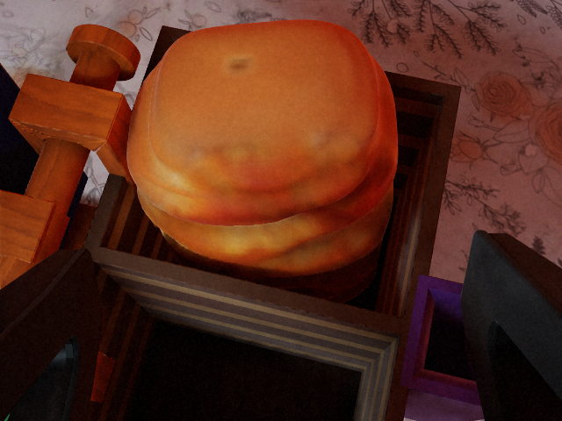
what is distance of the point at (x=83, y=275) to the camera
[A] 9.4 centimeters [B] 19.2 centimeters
A

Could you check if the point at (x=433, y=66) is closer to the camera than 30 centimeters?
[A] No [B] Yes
A

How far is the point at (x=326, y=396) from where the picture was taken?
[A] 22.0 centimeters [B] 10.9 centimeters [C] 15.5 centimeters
A

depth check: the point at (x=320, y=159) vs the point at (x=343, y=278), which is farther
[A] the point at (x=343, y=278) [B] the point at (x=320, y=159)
A

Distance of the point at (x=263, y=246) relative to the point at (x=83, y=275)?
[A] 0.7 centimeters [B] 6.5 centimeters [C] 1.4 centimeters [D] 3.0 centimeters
B

